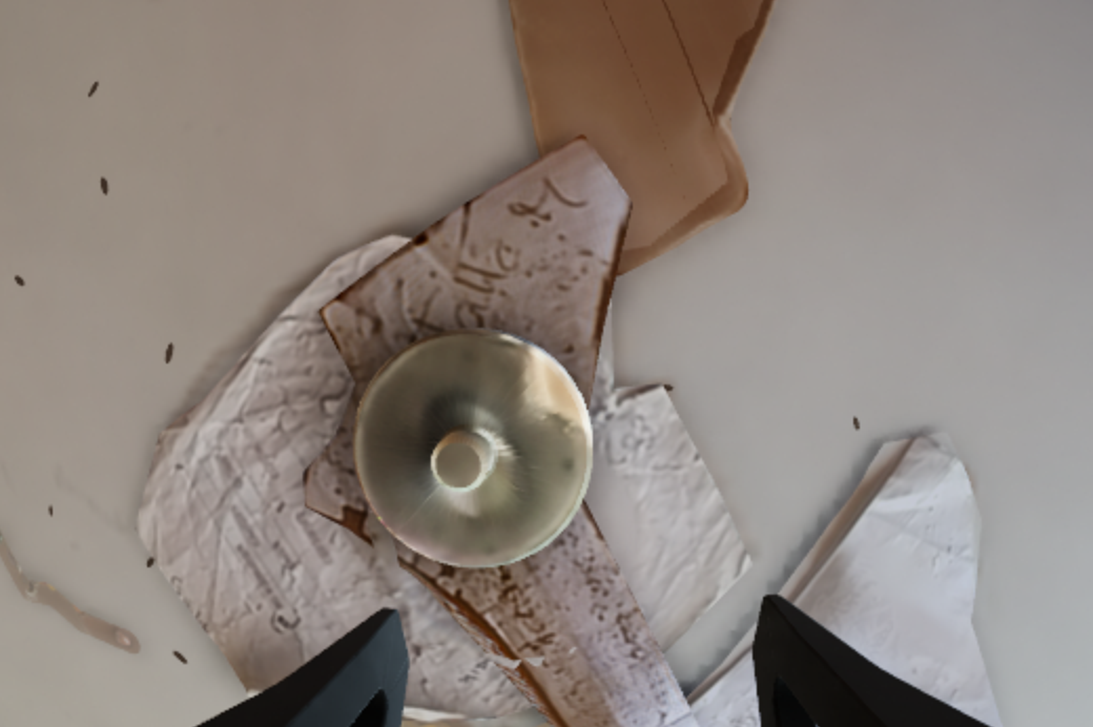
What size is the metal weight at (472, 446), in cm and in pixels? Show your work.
True span ≈ 6.8 cm
Edge pixels: (472, 327), (472, 566)
Span in pixels = 566 − 327 = 239 px
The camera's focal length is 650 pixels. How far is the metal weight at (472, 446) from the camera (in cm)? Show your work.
Distance from the camera = focal length × true span / span in pixels = 650 × 6.8 / 239 = 18.5 cm
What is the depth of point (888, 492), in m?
0.192
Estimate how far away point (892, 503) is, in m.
0.193
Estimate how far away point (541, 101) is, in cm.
17.1
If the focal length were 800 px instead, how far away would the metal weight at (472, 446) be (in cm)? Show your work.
Distance from the camera = focal length × true span / span in pixels = 800 × 6.8 / 239 = 22.8 cm
